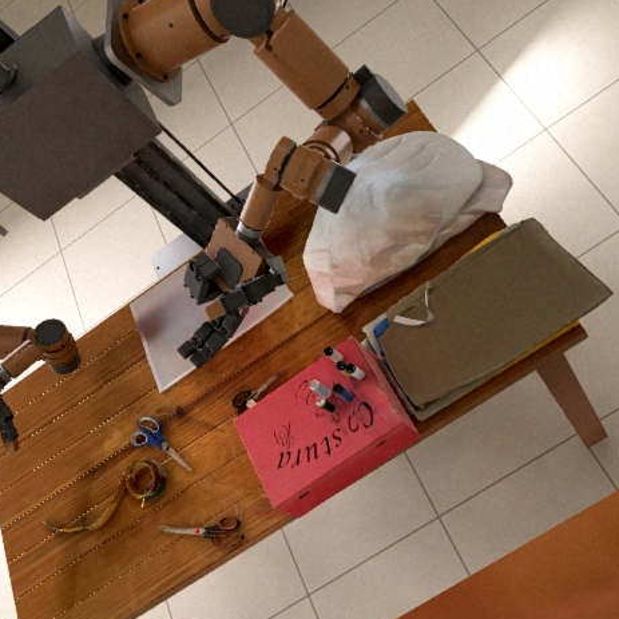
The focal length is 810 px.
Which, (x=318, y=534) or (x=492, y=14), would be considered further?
(x=492, y=14)

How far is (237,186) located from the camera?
10.265 feet

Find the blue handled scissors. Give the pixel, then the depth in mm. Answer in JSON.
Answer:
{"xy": [133, 440], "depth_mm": 1869}

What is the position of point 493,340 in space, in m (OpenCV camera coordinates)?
(0.346, 0.058, 1.516)

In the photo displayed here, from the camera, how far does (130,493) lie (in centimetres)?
180.1

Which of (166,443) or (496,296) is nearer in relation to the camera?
(496,296)

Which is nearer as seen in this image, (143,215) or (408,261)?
(408,261)

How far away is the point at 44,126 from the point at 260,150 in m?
1.588

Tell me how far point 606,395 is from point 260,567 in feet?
3.719

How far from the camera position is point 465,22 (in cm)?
293.9

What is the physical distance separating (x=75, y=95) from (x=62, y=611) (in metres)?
1.099

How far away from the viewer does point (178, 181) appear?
7.342 ft

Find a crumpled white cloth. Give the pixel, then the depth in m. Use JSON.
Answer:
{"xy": [368, 246], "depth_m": 1.697}

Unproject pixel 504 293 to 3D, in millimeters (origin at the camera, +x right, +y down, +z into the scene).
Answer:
(371, -30, 1540)

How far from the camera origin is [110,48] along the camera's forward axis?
5.017 feet

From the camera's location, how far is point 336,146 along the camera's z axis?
1436 mm

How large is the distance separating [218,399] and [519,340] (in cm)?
69.0

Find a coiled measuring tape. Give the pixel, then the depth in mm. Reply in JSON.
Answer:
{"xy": [157, 487], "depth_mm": 1790}

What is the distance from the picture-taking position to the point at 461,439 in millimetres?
2326

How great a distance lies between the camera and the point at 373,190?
170.2cm
